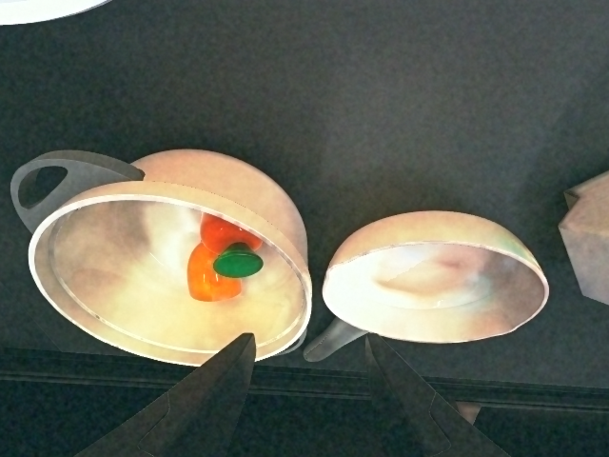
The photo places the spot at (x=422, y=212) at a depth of 13.2 cm.
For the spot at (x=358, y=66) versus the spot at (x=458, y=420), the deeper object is the spot at (x=358, y=66).
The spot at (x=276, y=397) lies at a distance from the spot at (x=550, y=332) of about 26.3 cm.
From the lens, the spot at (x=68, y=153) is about 10.7 cm away.
